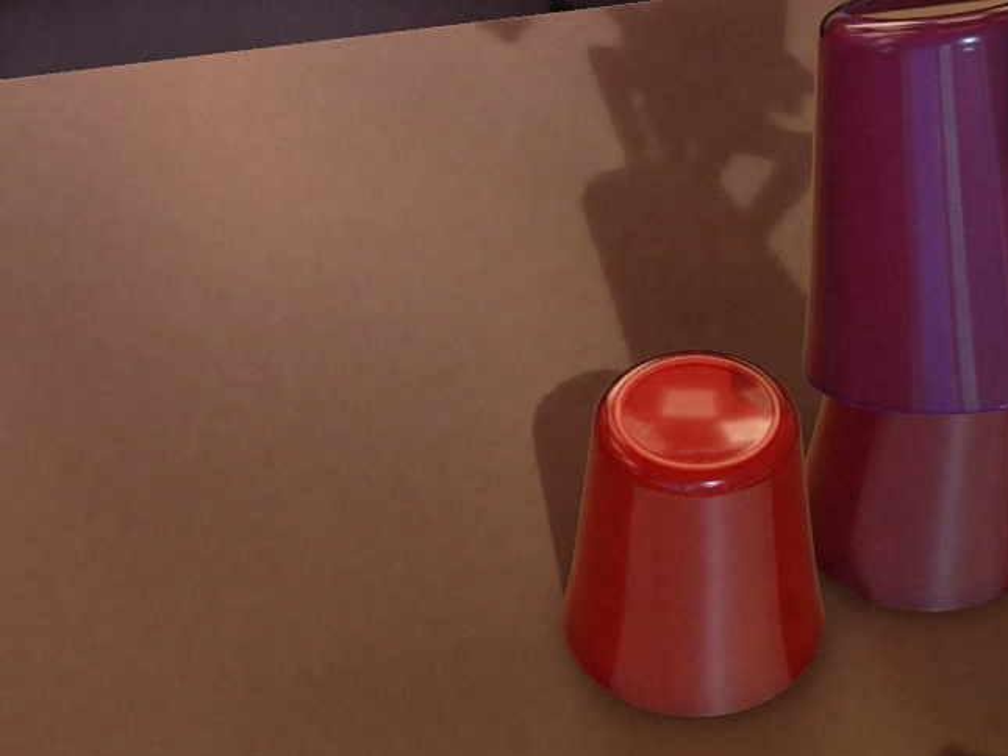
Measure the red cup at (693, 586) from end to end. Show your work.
True size ≈ 10.2 cm
Opposite edges: (693, 349), (693, 716)
Apparent size = 716 - 349 = 367 px
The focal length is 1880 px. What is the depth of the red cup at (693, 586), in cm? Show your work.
Depth = focal length × true size / apparent size = 1880 × 10.2 / 367 = 52.3 cm
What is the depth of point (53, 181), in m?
0.71
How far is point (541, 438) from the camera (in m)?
0.61
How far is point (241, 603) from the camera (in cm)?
56.0
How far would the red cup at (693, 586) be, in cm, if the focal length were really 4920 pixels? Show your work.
Depth = focal length × true size / apparent size = 4920 × 10.2 / 367 = 136.7 cm
